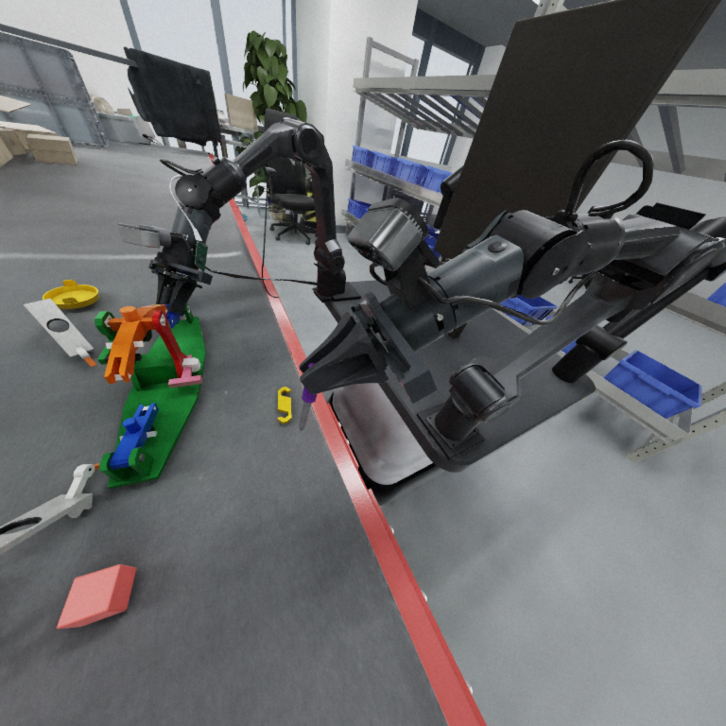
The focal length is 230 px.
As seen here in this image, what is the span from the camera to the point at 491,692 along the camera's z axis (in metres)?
0.743

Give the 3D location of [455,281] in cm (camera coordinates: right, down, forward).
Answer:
(7.5, -6.6, 19.0)

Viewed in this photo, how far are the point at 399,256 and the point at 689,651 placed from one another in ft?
6.064

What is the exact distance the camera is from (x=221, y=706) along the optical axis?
216 mm

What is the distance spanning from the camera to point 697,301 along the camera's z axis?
1.065 m

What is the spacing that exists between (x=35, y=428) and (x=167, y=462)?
0.671ft

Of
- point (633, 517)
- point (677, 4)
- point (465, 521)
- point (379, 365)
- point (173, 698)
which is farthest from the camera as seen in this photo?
point (633, 517)

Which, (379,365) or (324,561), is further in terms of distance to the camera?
(324,561)

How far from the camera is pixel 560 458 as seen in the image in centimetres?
141.4

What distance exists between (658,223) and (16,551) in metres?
0.796

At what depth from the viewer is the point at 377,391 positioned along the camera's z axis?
0.797 m

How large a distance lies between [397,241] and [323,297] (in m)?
0.707

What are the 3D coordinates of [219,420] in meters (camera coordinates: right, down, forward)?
(-0.250, 0.100, 0.409)

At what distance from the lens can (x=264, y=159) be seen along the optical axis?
484 millimetres

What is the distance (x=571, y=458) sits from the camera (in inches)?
56.21

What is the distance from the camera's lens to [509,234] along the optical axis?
0.199m

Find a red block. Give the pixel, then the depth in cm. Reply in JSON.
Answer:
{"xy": [87, 601], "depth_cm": 22.1}

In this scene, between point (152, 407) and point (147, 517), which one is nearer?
point (147, 517)

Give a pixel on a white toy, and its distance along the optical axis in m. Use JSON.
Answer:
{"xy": [78, 499], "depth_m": 0.281}

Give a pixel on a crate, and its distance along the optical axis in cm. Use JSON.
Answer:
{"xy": [663, 394], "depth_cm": 124.2}
